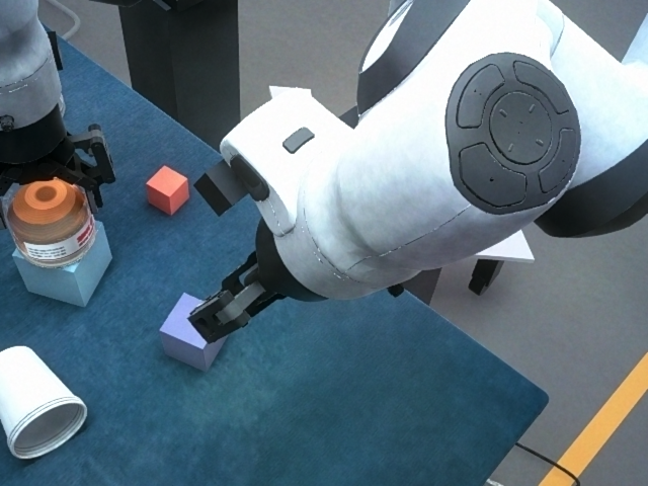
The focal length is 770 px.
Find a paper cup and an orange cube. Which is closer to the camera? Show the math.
Paper cup: at (30, 433), depth ≈ 75.3 cm
Orange cube: at (164, 182), depth ≈ 91.6 cm
Compare the depths: 75.3 < 91.6
Closer: paper cup
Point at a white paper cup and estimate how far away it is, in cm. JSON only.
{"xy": [24, 383], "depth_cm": 72.6}
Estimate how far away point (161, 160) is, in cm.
98.3
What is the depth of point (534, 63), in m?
0.339
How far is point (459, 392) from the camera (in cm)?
81.8
